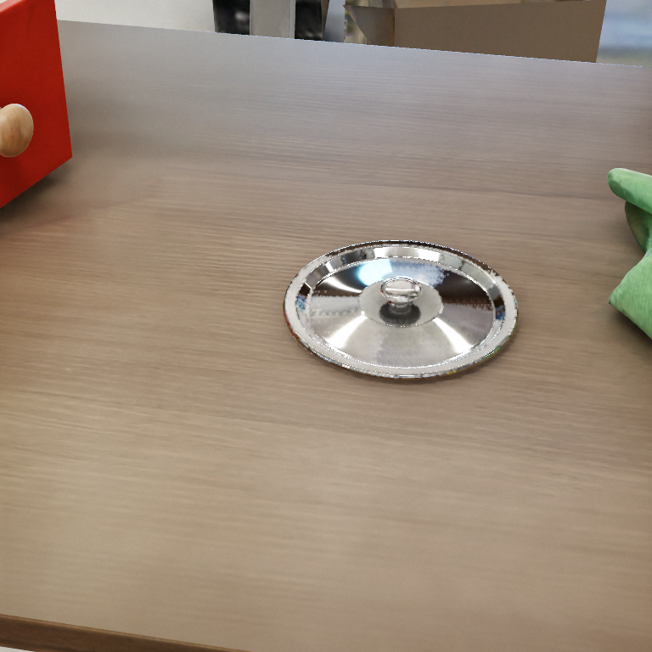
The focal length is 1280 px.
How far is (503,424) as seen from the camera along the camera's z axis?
48.3 cm

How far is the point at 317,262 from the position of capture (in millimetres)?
562

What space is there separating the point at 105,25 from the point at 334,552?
1.494 feet

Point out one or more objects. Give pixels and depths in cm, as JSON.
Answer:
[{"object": "pot lid", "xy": [462, 321], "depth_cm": 53.1}]

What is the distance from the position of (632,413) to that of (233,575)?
0.169m

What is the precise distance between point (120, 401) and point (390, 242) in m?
0.152

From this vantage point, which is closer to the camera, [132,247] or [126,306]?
[126,306]

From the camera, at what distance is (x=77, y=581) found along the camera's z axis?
1.377ft

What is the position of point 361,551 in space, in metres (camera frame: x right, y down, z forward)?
(0.012, 0.076, 0.430)

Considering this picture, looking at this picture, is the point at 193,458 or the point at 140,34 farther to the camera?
the point at 140,34

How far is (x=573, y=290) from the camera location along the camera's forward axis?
0.554m

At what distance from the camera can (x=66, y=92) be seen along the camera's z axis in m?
0.705

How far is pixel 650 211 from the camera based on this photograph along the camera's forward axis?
1.804 ft

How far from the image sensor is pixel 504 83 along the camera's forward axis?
0.716 meters

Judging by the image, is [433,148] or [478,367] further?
[433,148]

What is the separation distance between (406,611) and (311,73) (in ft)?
1.296

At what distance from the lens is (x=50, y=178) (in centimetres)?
63.0

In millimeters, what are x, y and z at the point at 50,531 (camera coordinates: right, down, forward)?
(-94, 70, 438)
